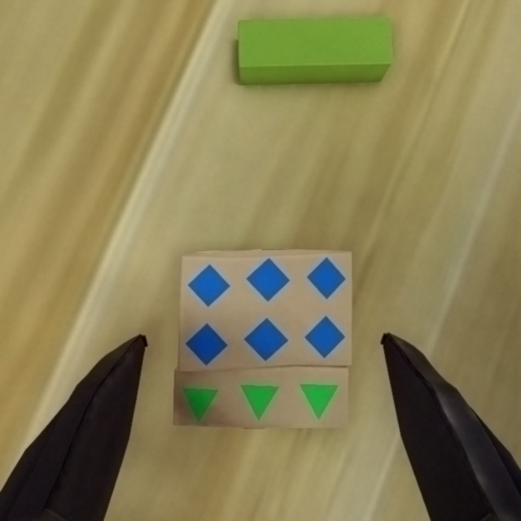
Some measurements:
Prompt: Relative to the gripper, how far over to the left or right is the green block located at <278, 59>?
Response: 7 mm right

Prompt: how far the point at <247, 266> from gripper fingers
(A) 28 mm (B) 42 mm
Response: (A) 28 mm

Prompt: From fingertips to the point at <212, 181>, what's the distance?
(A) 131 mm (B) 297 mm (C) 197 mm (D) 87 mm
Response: (D) 87 mm

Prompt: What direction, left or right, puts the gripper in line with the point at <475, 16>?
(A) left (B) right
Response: (B) right

